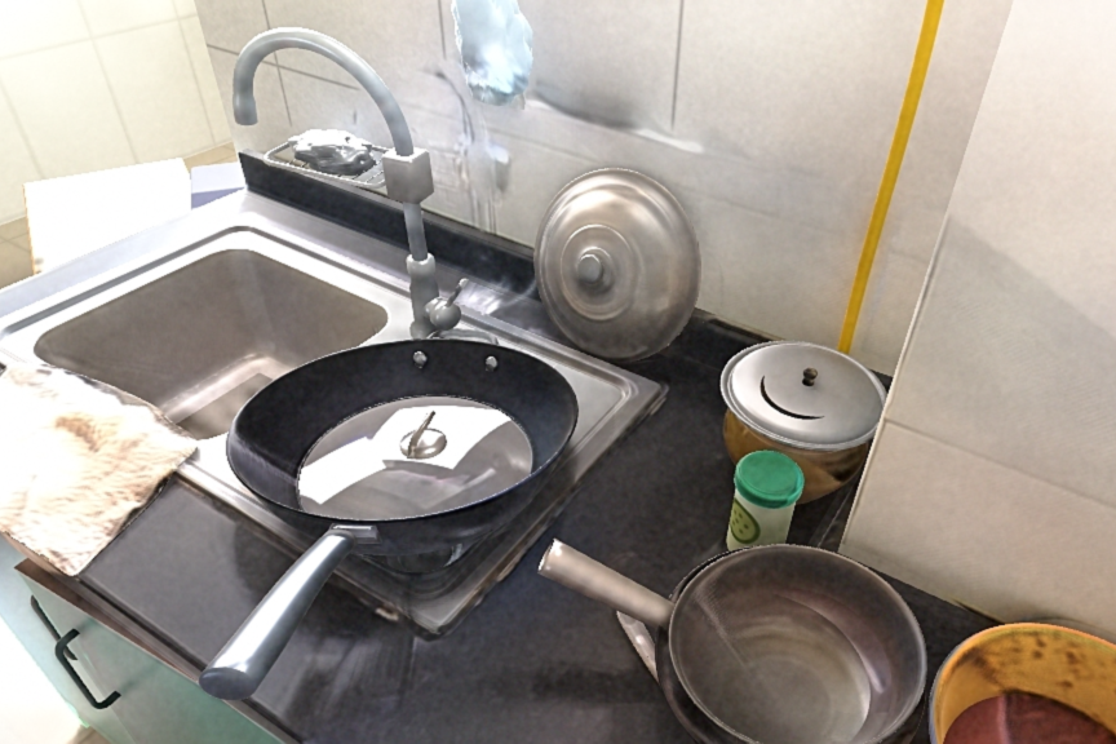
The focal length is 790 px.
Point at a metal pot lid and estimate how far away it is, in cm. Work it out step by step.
Pixel: (611, 248)
Edge pixels: (587, 173), (648, 356)
Span in pixels = √((648 - 587)² + (356 - 173)²) = 193 px
Physical span ≈ 23.3 cm
Distance from the camera = focal length × physical span / span in pixels = 790 × 23.3 / 193 = 95.4 cm
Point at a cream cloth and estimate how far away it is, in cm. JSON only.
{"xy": [102, 438], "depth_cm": 83.3}
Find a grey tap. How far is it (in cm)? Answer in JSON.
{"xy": [407, 182], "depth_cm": 86.3}
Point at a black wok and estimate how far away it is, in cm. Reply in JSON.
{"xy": [264, 448], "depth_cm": 80.3}
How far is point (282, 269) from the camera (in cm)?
115.1
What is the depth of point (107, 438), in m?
0.831
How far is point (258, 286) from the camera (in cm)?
120.1
